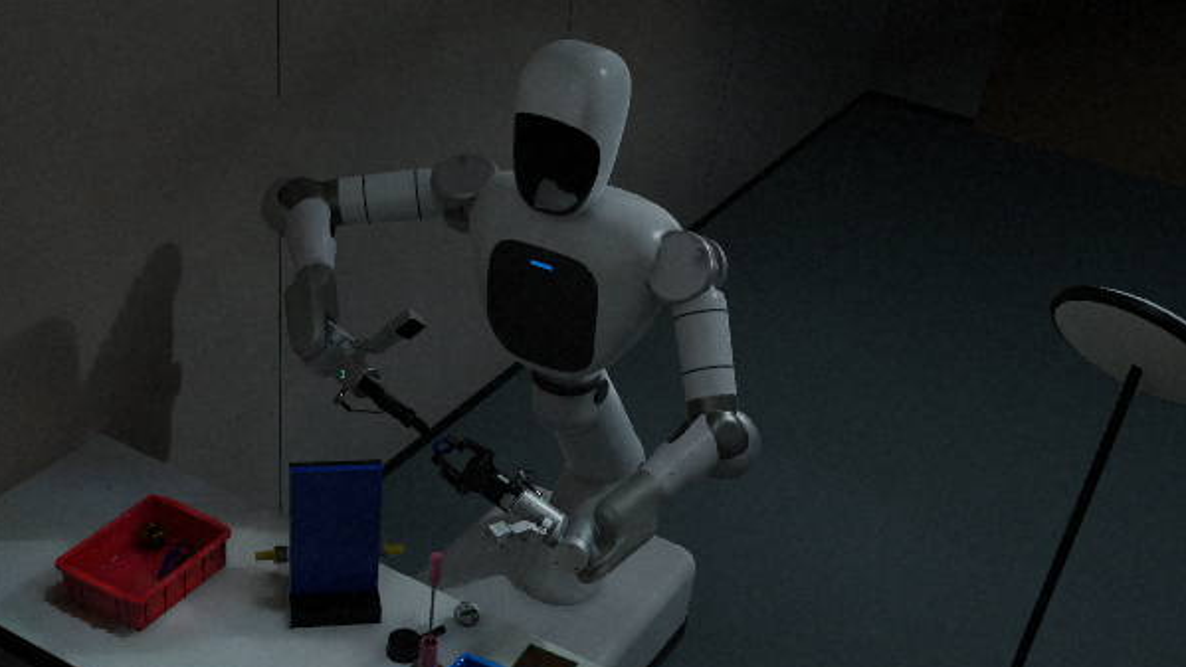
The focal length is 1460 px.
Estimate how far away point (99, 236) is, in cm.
257.2
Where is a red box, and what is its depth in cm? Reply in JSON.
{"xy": [117, 588], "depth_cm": 241.5}
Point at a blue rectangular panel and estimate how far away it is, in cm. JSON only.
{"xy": [321, 553], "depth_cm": 235.1}
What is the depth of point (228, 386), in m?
3.08
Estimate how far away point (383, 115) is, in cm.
320.6
